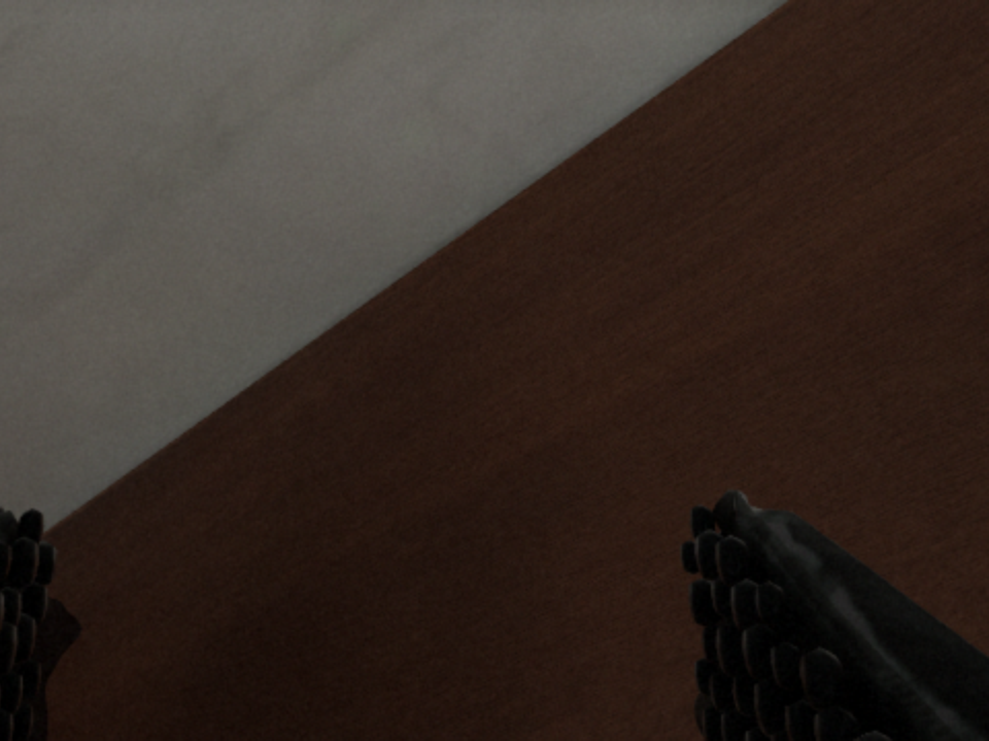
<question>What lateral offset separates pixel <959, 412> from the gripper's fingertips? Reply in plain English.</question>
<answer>The lateral move that lines the hand up with pixel <959, 412> is 6.9 in right.</answer>
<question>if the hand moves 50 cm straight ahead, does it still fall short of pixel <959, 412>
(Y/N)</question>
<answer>N</answer>
